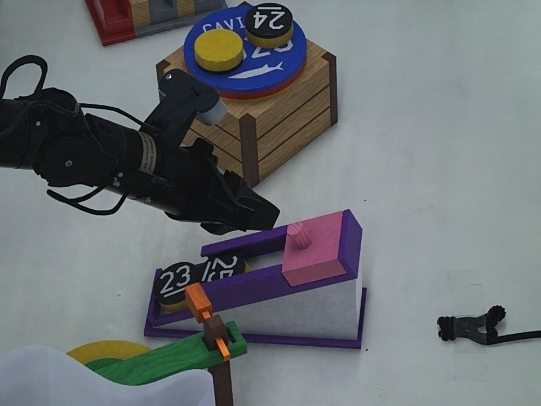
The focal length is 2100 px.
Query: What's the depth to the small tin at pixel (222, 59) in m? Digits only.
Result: 2.14
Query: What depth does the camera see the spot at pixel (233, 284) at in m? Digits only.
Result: 2.00
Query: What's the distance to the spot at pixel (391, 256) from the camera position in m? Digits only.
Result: 2.13
